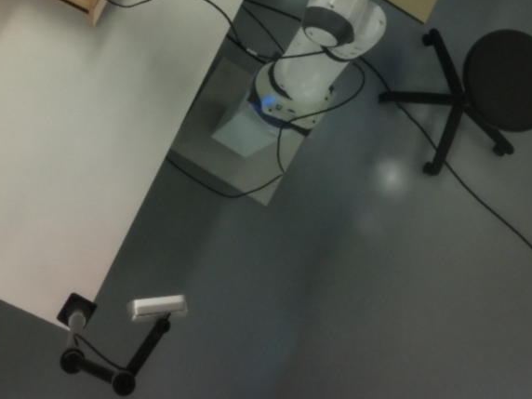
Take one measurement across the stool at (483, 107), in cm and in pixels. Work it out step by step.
Real size ≈ 58.3 cm
Edge pixels: (432, 28), (513, 153)
Size in pixels = √((513 − 432)² + (153 − 28)²) = 149 px
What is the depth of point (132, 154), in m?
1.864
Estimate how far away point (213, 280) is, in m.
2.618
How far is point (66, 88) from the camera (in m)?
1.853
